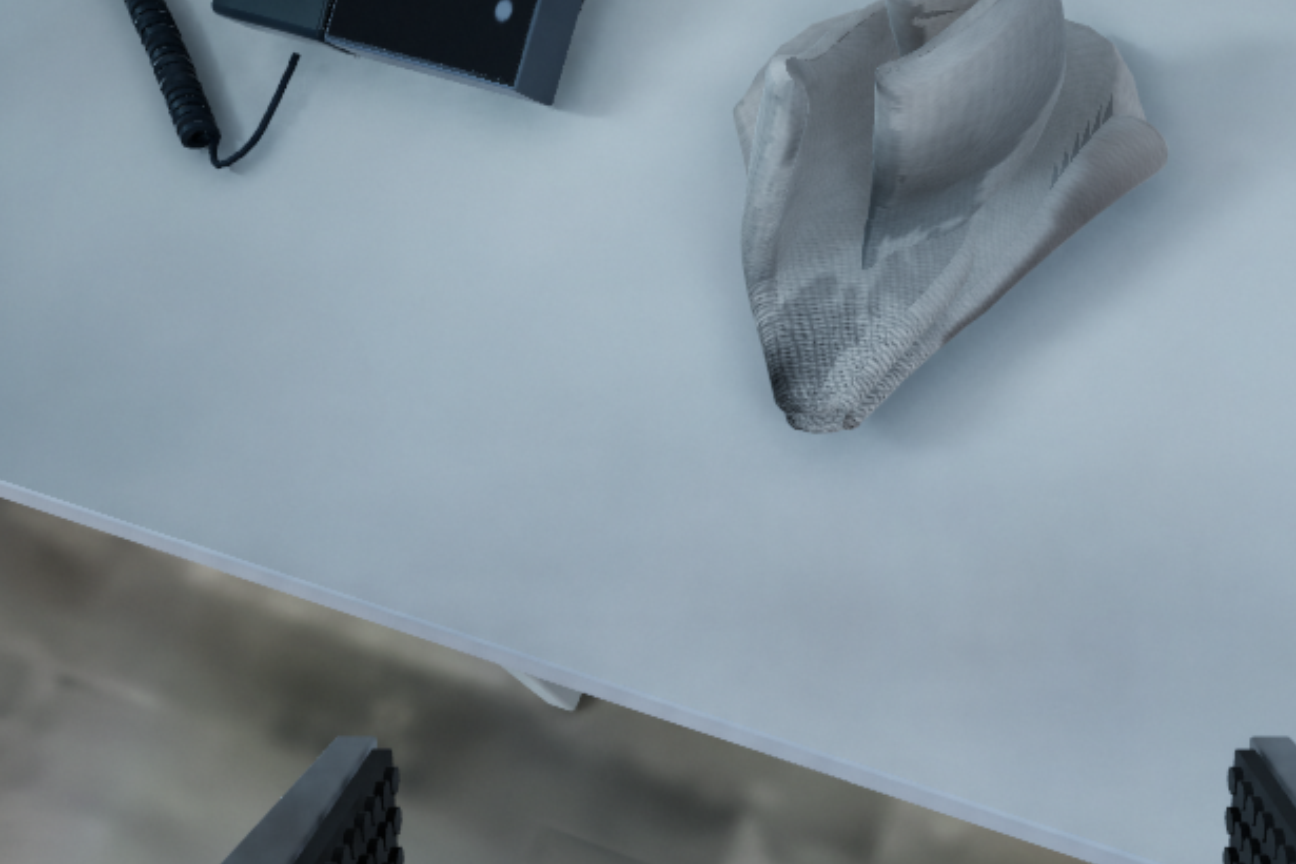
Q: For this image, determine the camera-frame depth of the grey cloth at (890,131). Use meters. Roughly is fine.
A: Maybe 0.37 meters.
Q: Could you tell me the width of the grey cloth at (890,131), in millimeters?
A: Just about 102 millimeters.
